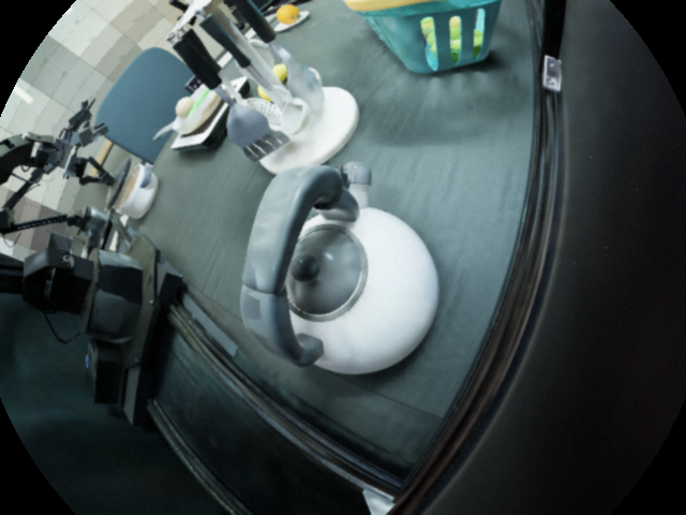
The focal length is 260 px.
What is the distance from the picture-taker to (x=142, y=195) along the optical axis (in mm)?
395

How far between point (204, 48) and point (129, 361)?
15.79 inches

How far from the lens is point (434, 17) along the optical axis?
6.08 inches

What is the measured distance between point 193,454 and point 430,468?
0.29m

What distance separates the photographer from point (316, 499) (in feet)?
0.54

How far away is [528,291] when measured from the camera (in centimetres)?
14.0

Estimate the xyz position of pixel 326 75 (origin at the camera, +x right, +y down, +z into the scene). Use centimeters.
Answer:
(-2.5, -26.9, 31.2)

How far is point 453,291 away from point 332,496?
21.5cm

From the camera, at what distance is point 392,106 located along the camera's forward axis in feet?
0.81

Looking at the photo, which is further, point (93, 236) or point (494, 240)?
point (93, 236)

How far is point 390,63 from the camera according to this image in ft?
0.89

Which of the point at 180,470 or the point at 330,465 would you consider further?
the point at 180,470

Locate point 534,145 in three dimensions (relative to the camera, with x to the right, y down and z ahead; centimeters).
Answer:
(18.0, -10.6, 17.7)

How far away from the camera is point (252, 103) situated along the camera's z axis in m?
0.25

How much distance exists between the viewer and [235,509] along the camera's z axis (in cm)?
16.9

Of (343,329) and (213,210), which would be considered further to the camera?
(213,210)

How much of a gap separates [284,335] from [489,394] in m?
0.14

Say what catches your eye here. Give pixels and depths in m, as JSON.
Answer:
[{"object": "kettle lid", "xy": [313, 265], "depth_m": 0.124}, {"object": "kitchen utensil", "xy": [296, 115], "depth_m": 0.241}, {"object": "toy slotted turner", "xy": [244, 131], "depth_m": 0.209}]
